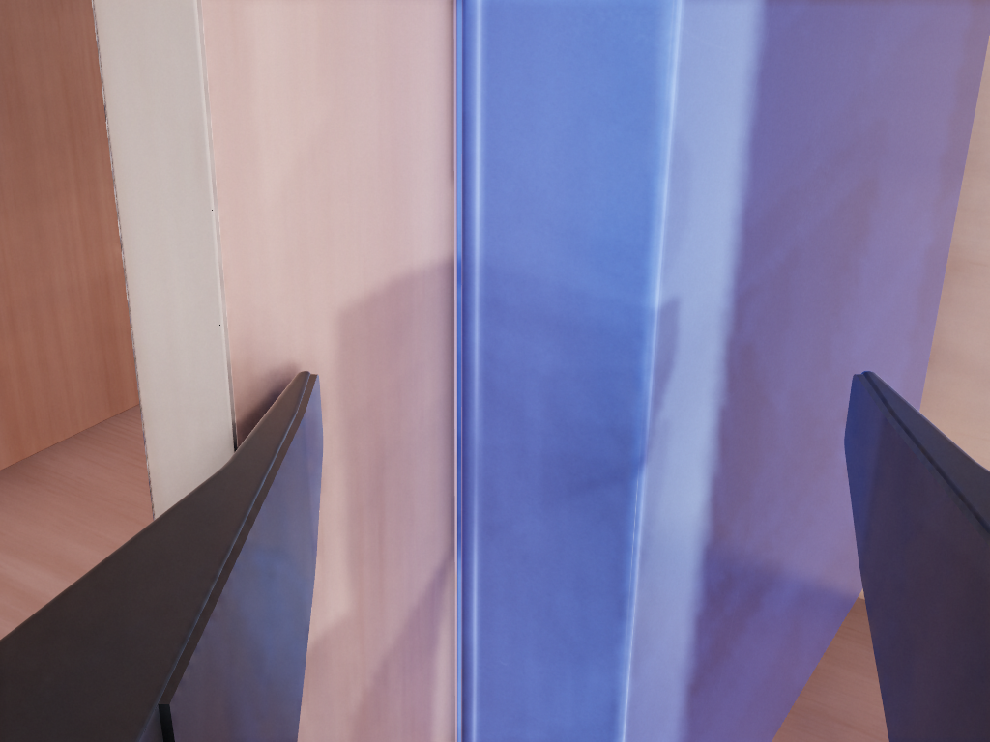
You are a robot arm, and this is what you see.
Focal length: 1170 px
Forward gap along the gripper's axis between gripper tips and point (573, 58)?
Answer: 2.5 centimetres
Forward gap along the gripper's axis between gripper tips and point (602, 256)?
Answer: 2.2 centimetres
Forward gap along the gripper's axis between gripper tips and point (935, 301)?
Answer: 20.9 centimetres
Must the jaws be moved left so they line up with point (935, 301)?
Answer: Nope
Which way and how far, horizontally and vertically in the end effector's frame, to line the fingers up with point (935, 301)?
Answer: Right: 13.1 centimetres, down: 6.4 centimetres
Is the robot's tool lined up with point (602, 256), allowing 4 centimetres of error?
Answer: Yep
